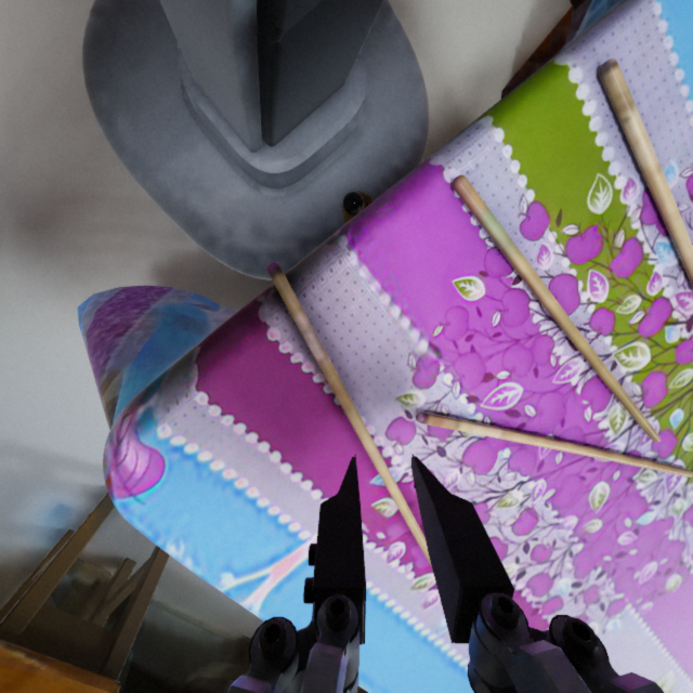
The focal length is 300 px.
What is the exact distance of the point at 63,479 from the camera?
829 mm

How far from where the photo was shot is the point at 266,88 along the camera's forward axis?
0.292 m

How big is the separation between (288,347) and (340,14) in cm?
30.4

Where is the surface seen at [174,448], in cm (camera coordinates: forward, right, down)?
(15.9, -9.2, 5.5)

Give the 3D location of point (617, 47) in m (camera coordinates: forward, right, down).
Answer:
(0.151, 0.138, -0.152)

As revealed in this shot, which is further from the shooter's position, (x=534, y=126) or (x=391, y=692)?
(x=391, y=692)

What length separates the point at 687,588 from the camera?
0.264 meters

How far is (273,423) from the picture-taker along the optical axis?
16.5cm

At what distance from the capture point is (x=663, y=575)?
0.835ft

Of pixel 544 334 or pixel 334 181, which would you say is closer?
pixel 544 334

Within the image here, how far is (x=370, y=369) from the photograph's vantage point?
16.8 centimetres

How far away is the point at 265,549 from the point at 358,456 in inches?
3.19

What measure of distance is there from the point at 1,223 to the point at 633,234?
1.094m

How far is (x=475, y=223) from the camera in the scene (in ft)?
0.523

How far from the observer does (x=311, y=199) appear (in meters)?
0.545

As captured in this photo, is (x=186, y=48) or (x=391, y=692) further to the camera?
(x=186, y=48)

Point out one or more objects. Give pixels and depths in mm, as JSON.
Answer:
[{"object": "wooden chopstick", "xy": [357, 421], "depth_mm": 165}]

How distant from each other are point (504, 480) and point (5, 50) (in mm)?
1140
